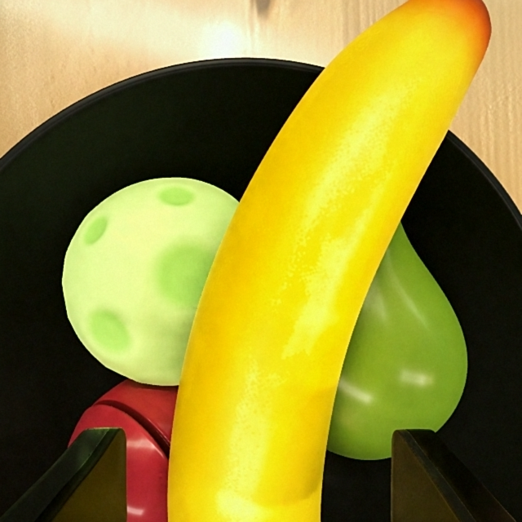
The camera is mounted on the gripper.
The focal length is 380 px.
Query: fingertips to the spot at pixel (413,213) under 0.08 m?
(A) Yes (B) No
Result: (B) No
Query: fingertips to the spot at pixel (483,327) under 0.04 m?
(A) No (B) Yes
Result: (A) No
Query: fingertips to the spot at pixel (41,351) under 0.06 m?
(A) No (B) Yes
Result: (A) No
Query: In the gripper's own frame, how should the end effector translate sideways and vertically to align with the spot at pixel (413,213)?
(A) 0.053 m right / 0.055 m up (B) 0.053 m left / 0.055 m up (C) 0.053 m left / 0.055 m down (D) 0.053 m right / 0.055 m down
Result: (A) 0.053 m right / 0.055 m up
